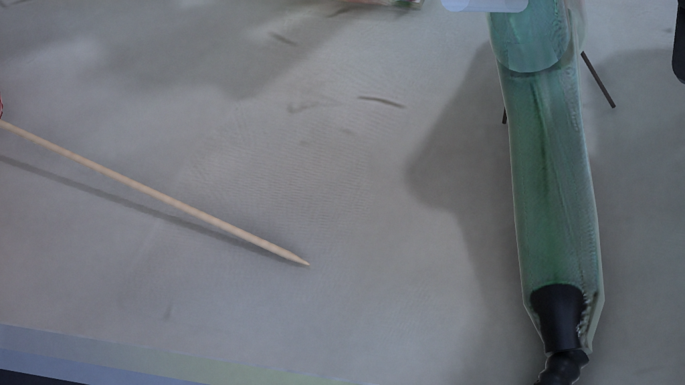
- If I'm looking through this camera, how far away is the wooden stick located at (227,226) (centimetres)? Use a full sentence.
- Judging by eye, the wooden stick located at (227,226) is 64.4 centimeters from the camera.
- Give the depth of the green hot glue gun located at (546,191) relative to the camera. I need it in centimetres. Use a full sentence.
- Looking through the camera, the green hot glue gun located at (546,191) is about 57.1 centimeters away.
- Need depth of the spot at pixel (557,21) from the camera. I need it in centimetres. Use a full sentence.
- The distance between the lens and the spot at pixel (557,21) is 56.8 centimeters.
